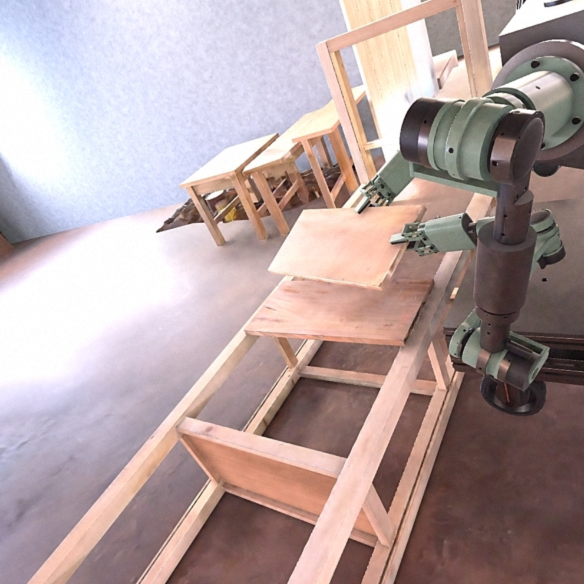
distance camera the light brown wooden board @ (316, 320)
Answer:
The light brown wooden board @ (316, 320) has a depth from the camera of 1.28 metres.
Is the camera more than 0.5 metres away from the light brown panel @ (356, 239)? Reply YES or NO.
Answer:
YES
What's the as-the-crow-flies distance from the light brown panel @ (356, 239) to the light brown wooden board @ (316, 320)?
Answer:
In the real scene, the light brown panel @ (356, 239) and the light brown wooden board @ (316, 320) are separated by 0.25 metres, point to point.
depth check: point (271, 153) beyond point (323, 59)? Reply YES or NO.
Answer:
YES
Is it more than 0.47 metres from the camera to point (461, 309)? Reply YES or NO.
Answer:
YES
What's the camera's distance to point (363, 36)?
Answer:
The camera sees point (363, 36) at a depth of 1.66 metres.
Is point (401, 492) nearer to the camera than point (359, 381), or the other way round?
Answer:
Measured from the camera, the closer of point (359, 381) and point (401, 492) is point (401, 492).
Could you estimate how far point (224, 438) is from the camera?
Answer:
The estimated depth of point (224, 438) from the camera is 1.08 metres.
